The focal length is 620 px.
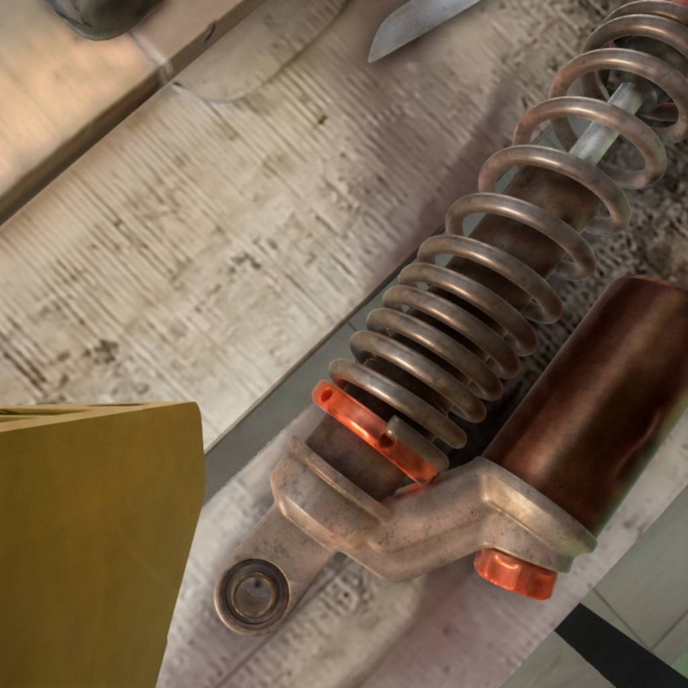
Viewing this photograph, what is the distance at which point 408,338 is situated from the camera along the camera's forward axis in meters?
0.228

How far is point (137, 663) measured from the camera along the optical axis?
6.3 centimetres

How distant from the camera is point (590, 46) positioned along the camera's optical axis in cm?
25.7

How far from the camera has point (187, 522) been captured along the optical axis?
0.260 ft

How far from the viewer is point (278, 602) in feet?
0.724

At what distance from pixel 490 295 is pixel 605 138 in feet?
0.300

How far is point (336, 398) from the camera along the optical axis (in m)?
0.217

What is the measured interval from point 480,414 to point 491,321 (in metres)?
0.034

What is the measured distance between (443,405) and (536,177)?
9.4 cm

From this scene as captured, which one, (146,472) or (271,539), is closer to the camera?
(146,472)

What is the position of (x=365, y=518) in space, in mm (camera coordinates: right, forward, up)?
(7, 216, -61)

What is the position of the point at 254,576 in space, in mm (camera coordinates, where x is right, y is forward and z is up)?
(-32, 219, -82)

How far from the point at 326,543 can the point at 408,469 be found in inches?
1.56

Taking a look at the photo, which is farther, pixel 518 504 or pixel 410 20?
pixel 410 20

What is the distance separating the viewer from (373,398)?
221mm

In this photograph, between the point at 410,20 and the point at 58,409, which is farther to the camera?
the point at 410,20

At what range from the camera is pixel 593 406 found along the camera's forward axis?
216 mm
